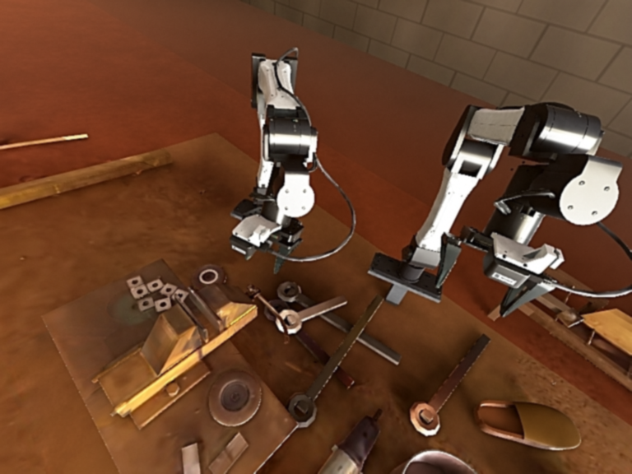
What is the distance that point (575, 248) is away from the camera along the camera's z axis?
1281mm

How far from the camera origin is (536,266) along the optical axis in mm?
344

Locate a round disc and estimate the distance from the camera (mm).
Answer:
[227, 406], 585 mm

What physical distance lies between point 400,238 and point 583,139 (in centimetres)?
81.4

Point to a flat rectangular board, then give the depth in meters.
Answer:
(78, 322), 0.655 meters

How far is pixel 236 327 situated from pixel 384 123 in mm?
1631

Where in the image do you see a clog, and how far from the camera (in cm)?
[544,434], 70.1 cm

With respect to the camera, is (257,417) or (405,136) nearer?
(257,417)

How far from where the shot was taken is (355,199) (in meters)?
1.303

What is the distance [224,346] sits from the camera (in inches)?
26.24

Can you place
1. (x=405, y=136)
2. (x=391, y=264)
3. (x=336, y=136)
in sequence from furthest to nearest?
(x=405, y=136) → (x=336, y=136) → (x=391, y=264)

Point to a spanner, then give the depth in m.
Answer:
(310,394), 0.705 m

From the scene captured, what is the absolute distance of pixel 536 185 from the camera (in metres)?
0.362

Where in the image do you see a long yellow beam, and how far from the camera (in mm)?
(6,197), 975 mm

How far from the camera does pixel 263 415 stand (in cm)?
58.6

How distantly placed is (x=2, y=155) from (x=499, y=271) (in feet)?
5.476

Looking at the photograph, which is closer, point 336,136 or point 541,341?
point 541,341

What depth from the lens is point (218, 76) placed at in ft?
6.593

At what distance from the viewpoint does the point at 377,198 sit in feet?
4.360

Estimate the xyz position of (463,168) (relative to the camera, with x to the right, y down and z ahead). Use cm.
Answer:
(31.2, -14.5, 63.8)

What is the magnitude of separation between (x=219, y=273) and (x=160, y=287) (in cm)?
21.1

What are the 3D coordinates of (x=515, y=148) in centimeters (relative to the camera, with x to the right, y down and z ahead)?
(26.8, -11.9, 40.5)

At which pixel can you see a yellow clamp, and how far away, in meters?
[132,383], 0.549 meters
